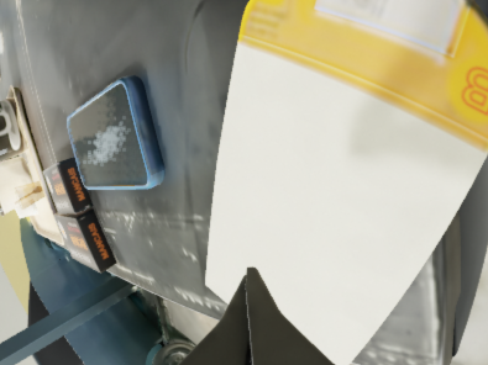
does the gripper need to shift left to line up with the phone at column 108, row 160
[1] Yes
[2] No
1

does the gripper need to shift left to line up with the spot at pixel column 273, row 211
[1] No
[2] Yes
1

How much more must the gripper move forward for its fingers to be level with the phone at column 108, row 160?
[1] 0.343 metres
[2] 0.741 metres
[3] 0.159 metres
3

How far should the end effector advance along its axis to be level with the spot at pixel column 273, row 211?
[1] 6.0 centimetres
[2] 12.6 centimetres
1

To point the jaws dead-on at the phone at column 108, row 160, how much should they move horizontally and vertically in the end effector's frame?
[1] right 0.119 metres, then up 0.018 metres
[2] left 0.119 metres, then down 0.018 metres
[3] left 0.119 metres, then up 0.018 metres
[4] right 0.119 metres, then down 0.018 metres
2

